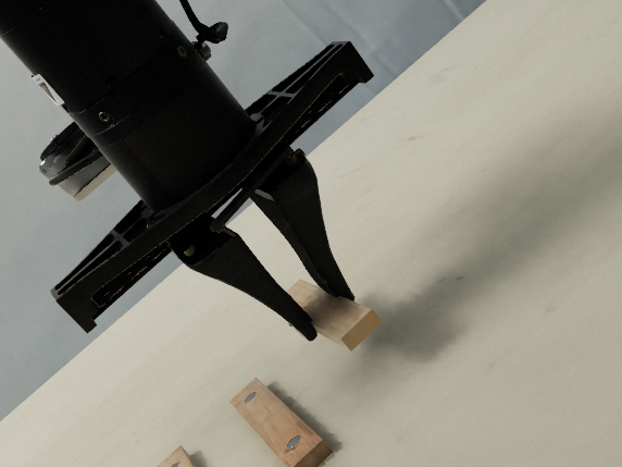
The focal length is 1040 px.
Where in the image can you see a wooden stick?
(272, 427)

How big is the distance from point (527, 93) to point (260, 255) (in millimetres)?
215

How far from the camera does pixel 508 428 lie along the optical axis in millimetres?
346

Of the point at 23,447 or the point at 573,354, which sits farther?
the point at 23,447

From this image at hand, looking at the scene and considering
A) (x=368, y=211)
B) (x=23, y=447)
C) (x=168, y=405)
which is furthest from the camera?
(x=23, y=447)

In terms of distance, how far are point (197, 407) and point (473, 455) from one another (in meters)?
0.239

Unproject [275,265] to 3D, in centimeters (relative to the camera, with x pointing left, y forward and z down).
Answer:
(2.3, 67.5, 2.1)

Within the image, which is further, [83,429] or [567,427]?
[83,429]

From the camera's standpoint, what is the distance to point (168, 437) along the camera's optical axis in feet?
1.796

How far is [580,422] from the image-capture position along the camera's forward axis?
32.3cm

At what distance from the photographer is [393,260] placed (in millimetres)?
543

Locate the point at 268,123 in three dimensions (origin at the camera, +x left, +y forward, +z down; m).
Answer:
(0.018, 0.433, -0.046)

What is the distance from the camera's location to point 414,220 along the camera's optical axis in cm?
57.1

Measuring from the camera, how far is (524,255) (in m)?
0.445

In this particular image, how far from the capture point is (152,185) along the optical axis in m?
0.416

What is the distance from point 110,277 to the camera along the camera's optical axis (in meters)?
0.419

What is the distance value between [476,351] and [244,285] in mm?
101

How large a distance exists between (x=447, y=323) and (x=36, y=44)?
20.1 cm
